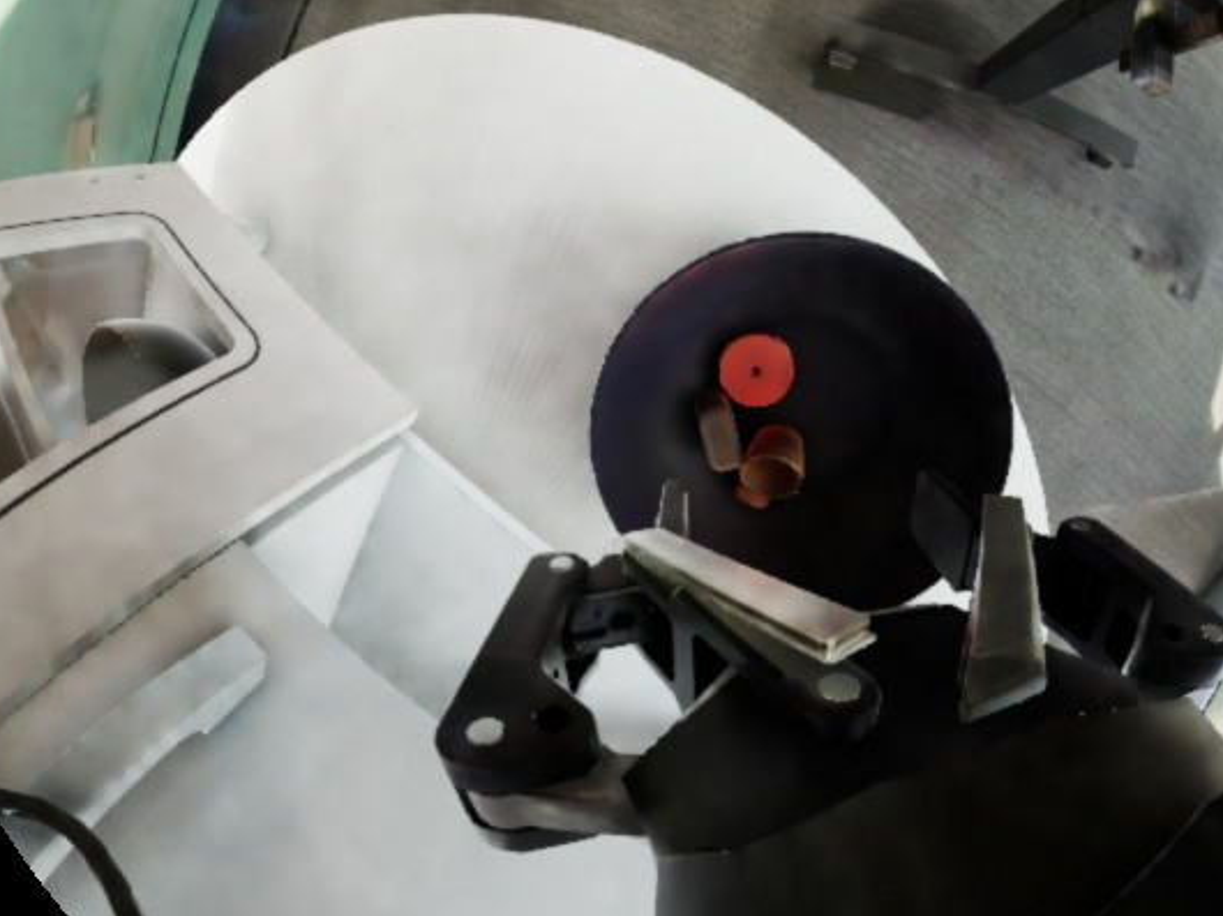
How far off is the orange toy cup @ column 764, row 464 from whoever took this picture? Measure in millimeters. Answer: 269 millimeters
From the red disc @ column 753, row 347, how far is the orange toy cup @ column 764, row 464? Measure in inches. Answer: 2.4 inches
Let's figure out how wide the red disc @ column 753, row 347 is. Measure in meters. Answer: 0.035 meters
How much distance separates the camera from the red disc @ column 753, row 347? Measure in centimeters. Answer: 24.6 centimeters
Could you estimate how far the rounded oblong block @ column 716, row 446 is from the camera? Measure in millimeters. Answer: 250 millimeters
